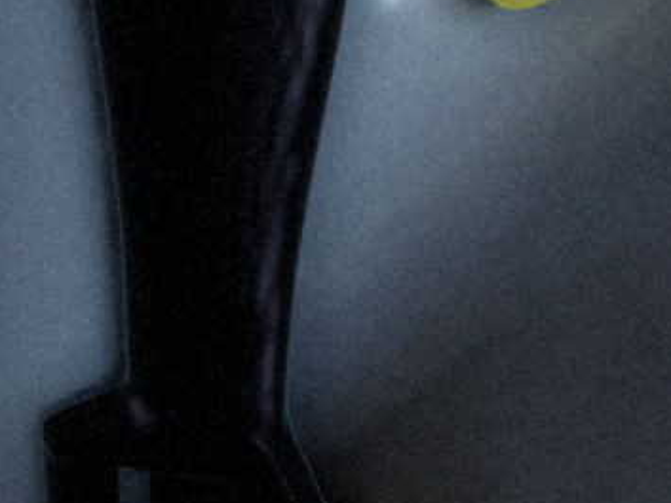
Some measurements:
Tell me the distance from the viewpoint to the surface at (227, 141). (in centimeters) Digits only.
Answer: 9.5
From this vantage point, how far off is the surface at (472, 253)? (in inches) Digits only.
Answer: 4.5
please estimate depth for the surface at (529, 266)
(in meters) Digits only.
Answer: 0.117
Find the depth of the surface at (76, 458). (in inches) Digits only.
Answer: 4.4
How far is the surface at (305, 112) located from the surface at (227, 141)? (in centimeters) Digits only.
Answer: 0.8
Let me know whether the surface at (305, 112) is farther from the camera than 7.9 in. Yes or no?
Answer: no
